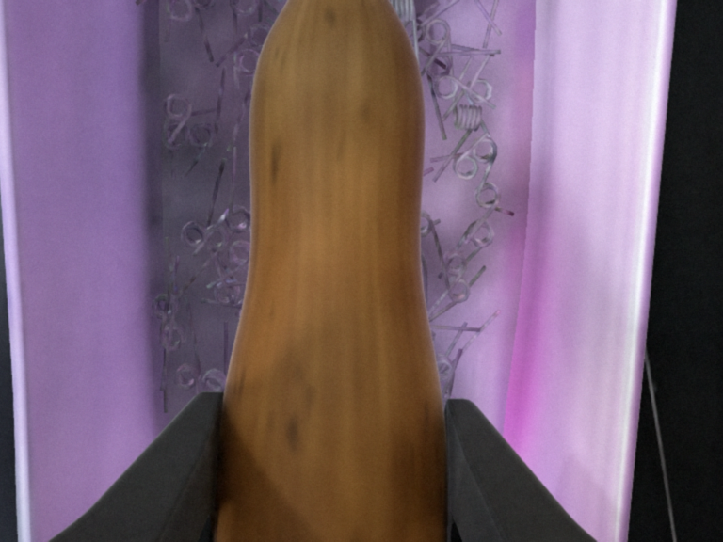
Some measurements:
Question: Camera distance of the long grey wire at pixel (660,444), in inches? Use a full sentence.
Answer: From where the picture was taken, the long grey wire at pixel (660,444) is about 6.6 inches away.

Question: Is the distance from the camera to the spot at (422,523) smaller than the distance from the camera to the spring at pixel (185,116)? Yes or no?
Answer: yes

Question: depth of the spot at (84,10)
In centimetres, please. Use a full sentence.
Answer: The estimated depth of the spot at (84,10) from the camera is 12.3 centimetres.

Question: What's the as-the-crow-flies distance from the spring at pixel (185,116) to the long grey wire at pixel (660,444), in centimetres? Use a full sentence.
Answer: The spring at pixel (185,116) and the long grey wire at pixel (660,444) sit about 9.6 centimetres from each other.

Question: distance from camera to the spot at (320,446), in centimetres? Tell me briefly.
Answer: The spot at (320,446) is at a depth of 10.3 centimetres.

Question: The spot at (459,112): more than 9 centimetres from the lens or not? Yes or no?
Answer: yes

